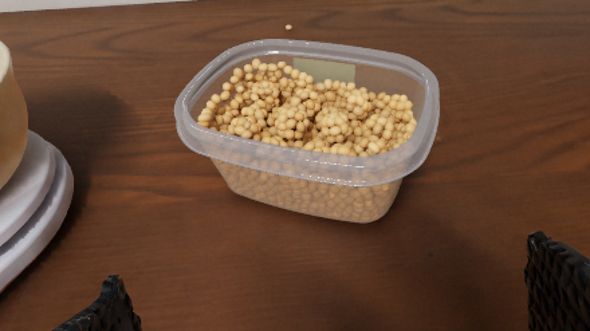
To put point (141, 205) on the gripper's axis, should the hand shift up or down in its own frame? down
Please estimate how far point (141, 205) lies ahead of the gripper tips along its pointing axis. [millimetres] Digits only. 188
